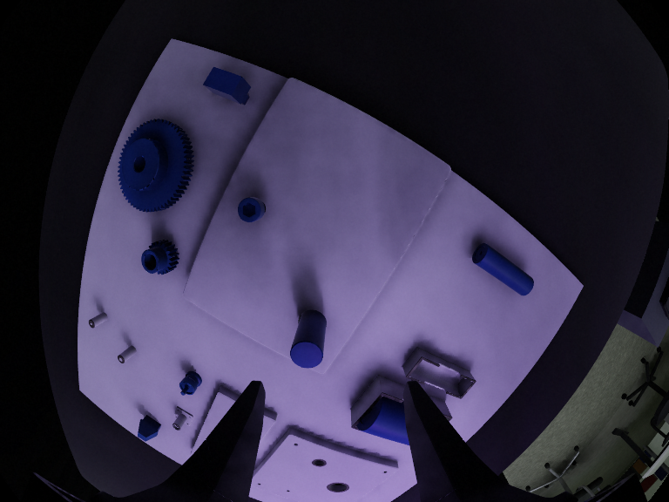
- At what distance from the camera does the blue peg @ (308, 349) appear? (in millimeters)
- Around 124mm
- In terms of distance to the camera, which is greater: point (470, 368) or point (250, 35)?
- Point (470, 368)
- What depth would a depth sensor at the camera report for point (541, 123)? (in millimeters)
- Around 151mm
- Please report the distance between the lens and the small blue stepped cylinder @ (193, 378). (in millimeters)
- Around 180mm
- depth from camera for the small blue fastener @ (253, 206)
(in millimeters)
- Around 137mm
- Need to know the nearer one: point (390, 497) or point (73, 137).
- Point (73, 137)
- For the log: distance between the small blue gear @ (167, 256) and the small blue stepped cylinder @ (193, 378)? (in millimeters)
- Around 98mm
